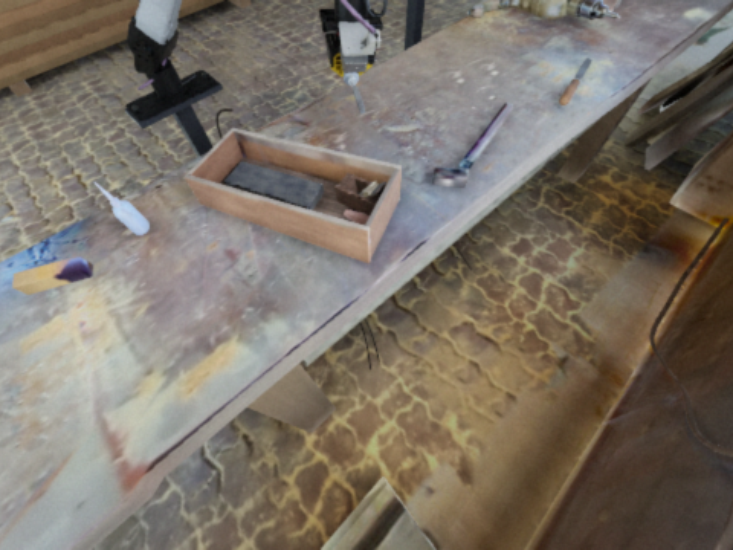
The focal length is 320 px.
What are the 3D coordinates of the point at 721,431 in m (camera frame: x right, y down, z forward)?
(0.665, 0.294, 0.612)

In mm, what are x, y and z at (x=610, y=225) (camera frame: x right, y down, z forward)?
(1047, -214, 1400)

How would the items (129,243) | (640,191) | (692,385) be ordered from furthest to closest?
(640,191)
(692,385)
(129,243)

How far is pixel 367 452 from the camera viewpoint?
3.219 feet

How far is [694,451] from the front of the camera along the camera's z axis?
631 mm

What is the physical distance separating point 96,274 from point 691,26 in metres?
1.486

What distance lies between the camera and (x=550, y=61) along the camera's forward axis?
79.3cm

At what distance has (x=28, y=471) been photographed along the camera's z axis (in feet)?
1.259

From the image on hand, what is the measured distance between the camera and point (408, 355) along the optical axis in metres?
1.132

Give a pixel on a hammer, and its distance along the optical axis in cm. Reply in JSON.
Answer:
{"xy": [451, 177], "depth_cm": 57.3}

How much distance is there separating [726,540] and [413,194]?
0.652 meters

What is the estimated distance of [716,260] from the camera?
1.178 meters

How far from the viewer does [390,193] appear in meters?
0.504

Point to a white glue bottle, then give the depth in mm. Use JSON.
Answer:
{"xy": [129, 217], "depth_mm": 520}

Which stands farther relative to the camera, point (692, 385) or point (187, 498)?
point (187, 498)

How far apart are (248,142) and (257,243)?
0.210m

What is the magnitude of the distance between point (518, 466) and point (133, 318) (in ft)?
3.452

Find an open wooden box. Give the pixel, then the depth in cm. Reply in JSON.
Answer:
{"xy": [255, 147], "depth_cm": 60.8}

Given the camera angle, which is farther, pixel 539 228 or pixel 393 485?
pixel 539 228

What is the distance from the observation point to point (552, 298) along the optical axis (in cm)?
122.5
